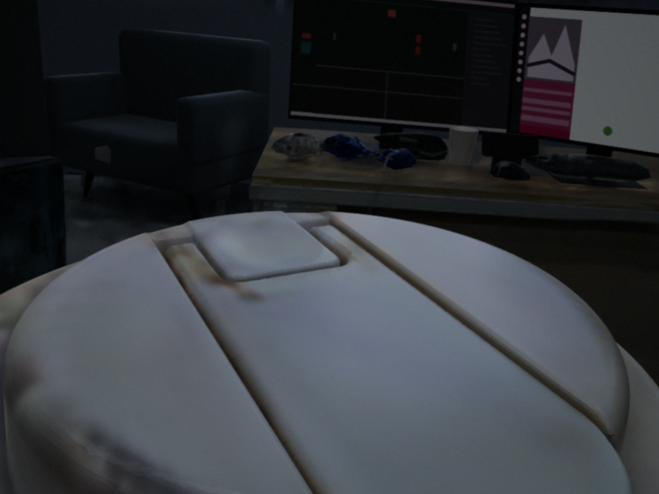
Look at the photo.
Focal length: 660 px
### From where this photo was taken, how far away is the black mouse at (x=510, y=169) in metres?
1.48

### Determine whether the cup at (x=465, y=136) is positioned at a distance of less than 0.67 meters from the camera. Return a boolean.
False

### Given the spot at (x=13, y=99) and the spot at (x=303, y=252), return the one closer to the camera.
spot at (x=303, y=252)

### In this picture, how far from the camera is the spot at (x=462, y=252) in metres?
0.08

